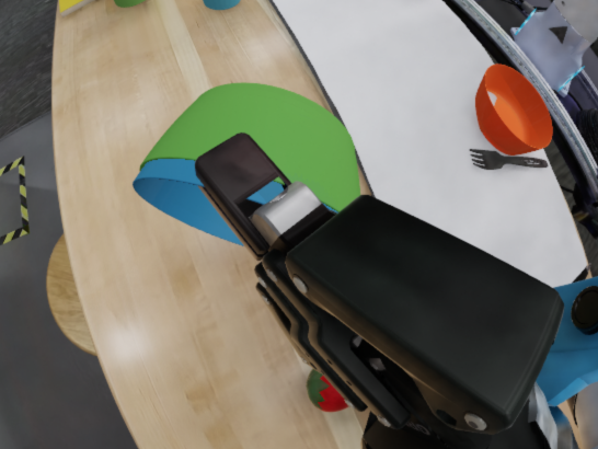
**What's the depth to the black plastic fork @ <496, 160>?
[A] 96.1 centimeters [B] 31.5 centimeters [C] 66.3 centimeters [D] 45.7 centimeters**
B

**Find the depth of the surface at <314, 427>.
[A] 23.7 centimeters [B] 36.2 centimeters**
A

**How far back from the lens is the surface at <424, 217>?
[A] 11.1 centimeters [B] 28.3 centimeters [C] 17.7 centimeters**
B

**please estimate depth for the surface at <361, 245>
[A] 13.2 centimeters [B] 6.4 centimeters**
B

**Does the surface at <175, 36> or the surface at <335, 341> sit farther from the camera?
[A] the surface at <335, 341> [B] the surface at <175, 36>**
B

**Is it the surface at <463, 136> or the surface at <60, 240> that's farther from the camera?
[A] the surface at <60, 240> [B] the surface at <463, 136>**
A

